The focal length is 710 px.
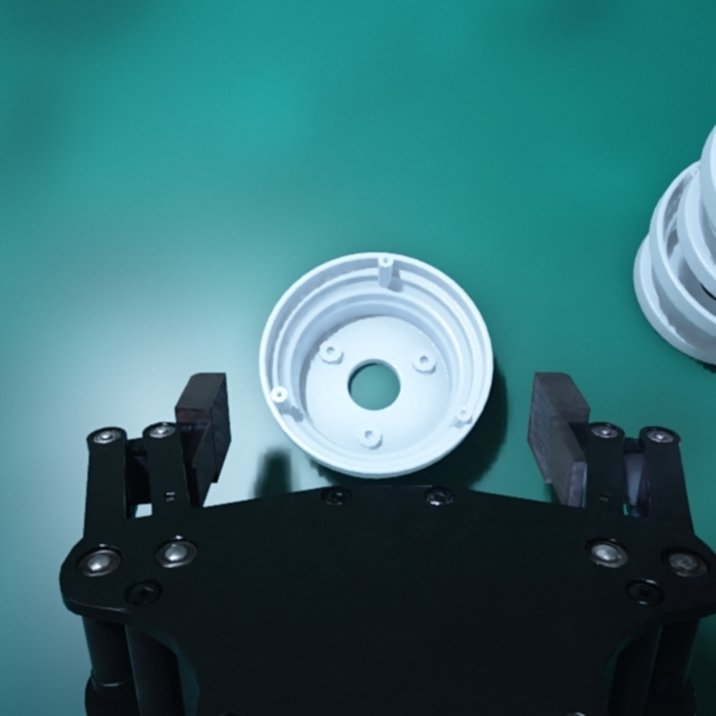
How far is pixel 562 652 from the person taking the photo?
3.22 inches

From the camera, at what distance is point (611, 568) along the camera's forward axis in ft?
0.312

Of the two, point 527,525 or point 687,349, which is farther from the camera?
point 687,349

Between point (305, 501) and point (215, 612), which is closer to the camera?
point (215, 612)

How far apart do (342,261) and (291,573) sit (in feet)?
0.357

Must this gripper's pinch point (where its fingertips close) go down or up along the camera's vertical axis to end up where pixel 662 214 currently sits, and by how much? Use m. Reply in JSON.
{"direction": "up", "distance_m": 0.051}

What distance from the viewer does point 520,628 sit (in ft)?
0.280

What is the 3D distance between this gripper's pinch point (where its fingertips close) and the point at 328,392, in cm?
4.1

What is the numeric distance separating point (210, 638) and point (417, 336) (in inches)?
5.26

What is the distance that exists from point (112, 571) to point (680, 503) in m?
0.088

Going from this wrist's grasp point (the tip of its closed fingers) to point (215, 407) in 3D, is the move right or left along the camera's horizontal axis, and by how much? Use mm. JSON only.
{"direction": "left", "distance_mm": 35}

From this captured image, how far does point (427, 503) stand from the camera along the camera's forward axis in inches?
4.28

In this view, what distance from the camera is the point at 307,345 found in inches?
7.88

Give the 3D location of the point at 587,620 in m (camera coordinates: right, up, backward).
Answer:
(0.028, -0.032, -0.086)

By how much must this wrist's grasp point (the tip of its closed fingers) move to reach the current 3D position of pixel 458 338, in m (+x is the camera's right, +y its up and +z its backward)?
(0.022, 0.017, -0.029)

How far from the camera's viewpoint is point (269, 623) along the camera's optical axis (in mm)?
86

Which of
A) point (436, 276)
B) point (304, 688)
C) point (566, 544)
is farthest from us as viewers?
point (436, 276)

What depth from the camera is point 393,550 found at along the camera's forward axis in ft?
0.323

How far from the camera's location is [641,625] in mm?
86

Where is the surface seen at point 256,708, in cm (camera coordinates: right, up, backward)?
(-1.1, -3.7, -7.5)

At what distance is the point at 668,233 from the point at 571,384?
3.02 inches

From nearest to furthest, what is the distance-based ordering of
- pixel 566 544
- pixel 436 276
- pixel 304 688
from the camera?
1. pixel 304 688
2. pixel 566 544
3. pixel 436 276

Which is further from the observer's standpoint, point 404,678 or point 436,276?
point 436,276

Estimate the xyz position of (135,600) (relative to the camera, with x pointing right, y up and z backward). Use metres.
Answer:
(-0.028, -0.031, -0.090)

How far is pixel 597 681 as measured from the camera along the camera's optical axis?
0.078 meters

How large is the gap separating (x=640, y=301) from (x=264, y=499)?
0.486 feet

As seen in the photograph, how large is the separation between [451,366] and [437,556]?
0.337 ft
